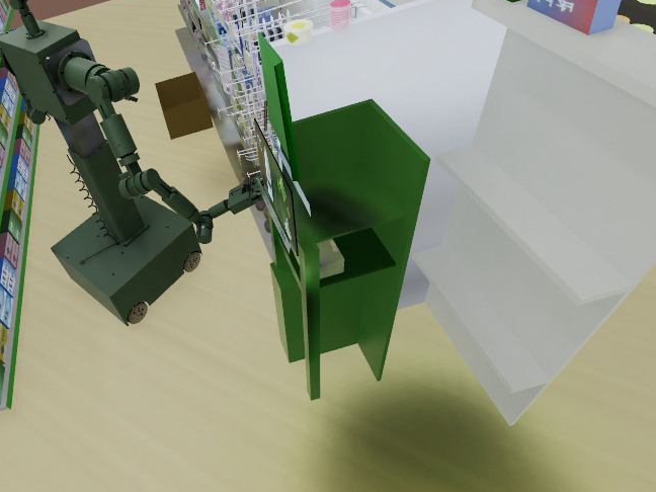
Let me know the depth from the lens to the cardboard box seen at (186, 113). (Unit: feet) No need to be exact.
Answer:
10
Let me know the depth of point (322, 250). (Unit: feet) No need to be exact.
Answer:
5
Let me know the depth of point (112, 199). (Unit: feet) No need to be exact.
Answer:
6
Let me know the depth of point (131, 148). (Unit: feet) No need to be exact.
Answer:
4
